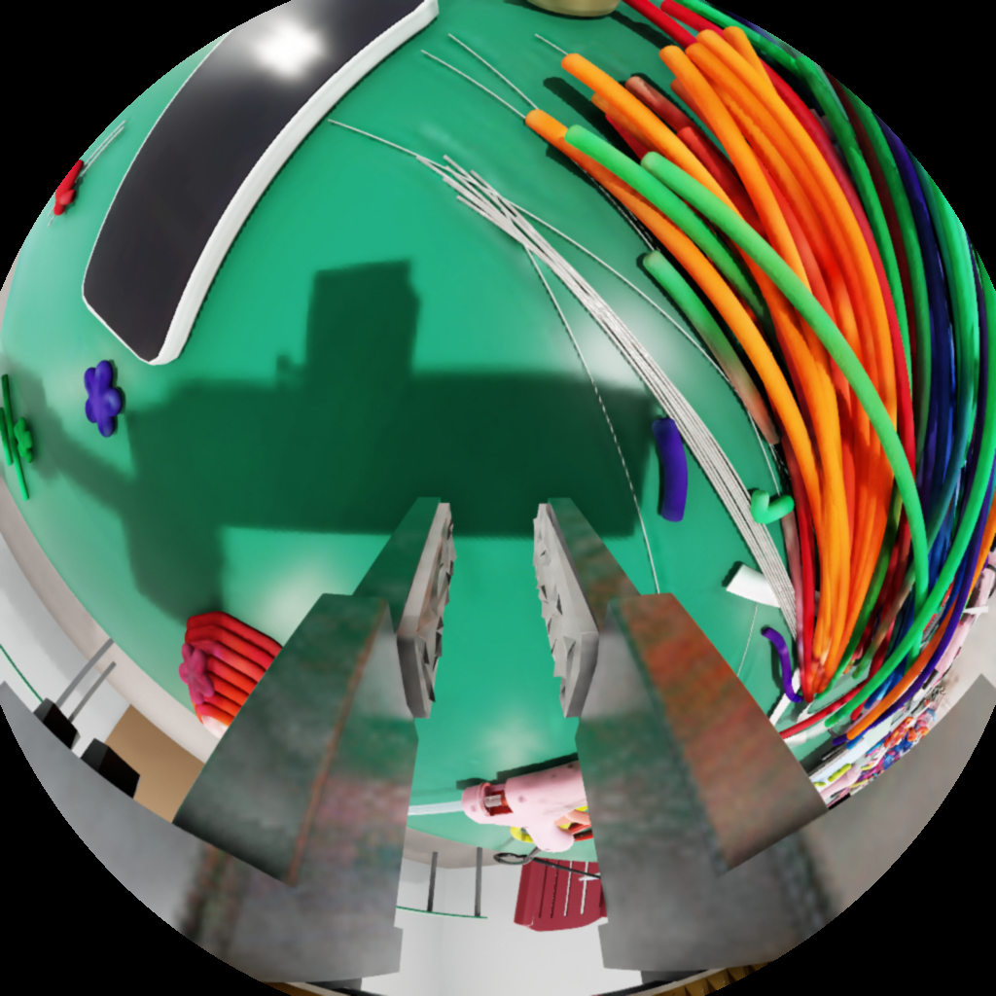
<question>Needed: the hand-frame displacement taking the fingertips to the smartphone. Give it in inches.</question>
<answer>left by 3.5in, then up by 3.2in, then forward by 0.8in</answer>
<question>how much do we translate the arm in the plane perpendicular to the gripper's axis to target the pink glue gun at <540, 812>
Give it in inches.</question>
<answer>right by 1.0in, then down by 7.4in</answer>
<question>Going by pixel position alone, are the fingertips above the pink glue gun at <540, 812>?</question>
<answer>yep</answer>
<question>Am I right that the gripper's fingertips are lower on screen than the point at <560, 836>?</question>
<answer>nope</answer>
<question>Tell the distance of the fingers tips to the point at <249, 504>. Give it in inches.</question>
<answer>3.6in</answer>
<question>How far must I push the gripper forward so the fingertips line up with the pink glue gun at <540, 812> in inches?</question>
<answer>0.6in</answer>
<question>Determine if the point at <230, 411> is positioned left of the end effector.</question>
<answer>yep</answer>
